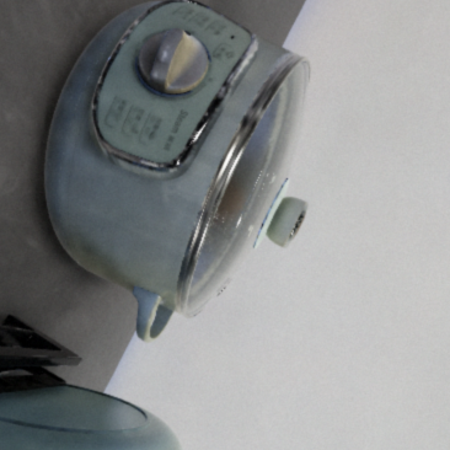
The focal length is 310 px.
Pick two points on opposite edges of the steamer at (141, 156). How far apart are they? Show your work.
True size ≈ 19.6 cm
Endpoints: (89, 271), (210, 7)
Size in pixels = √((210 − 89)² + (271 − 7)²) = 290 px
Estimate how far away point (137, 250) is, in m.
0.209
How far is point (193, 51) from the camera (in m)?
0.171
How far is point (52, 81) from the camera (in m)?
0.208
